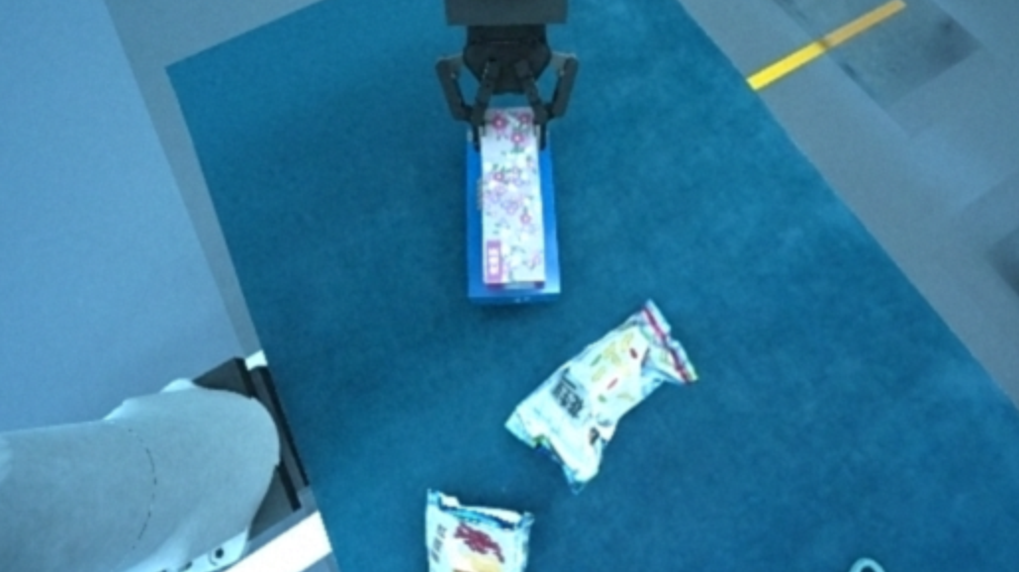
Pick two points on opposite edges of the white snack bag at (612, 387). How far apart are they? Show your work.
Actual span ≈ 17.5 cm
Edges: (544, 452), (670, 334)
Span in the image = sqrt((670 - 544)^2 + (452 - 334)^2) = 173 px
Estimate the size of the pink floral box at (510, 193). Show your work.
Actual span ≈ 19.1 cm
Edges: (507, 109), (514, 288)
Span in the image = sqrt((514 - 507)^2 + (288 - 109)^2) = 179 px
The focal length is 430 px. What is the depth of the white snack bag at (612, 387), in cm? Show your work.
Distance from the camera = focal length * actual span / span in the image = 430 * 17.5 / 173 = 43.5 cm
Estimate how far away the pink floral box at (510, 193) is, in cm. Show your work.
Distance from the camera = focal length * actual span / span in the image = 430 * 19.1 / 179 = 45.9 cm
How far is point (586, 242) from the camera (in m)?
0.530
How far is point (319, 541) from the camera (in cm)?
87.5
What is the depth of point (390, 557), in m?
0.425
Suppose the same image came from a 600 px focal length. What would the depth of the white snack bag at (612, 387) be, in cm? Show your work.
Distance from the camera = focal length * actual span / span in the image = 600 * 17.5 / 173 = 60.7 cm
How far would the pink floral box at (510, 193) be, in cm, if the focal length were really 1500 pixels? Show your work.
Distance from the camera = focal length * actual span / span in the image = 1500 * 19.1 / 179 = 160.1 cm
